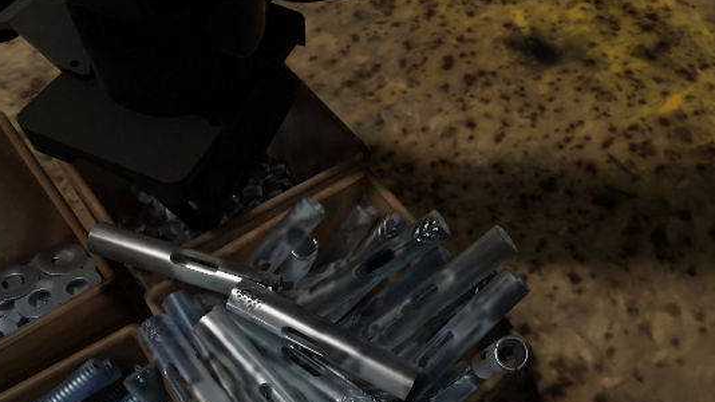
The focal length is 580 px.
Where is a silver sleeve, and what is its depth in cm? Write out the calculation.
Position in the image: (288, 314)
Endpoints: (231, 291), (412, 383)
Apparent span = sqrt((412 - 231)^2 + (383 - 291)^2) = 203 px
Real span: about 6.9 cm
Distance from the camera = focal length * real span / apparent span = 580 * 6.9 / 203 = 19.7 cm
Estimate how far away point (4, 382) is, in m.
0.22
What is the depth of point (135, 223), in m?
0.34
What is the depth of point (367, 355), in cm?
19.7
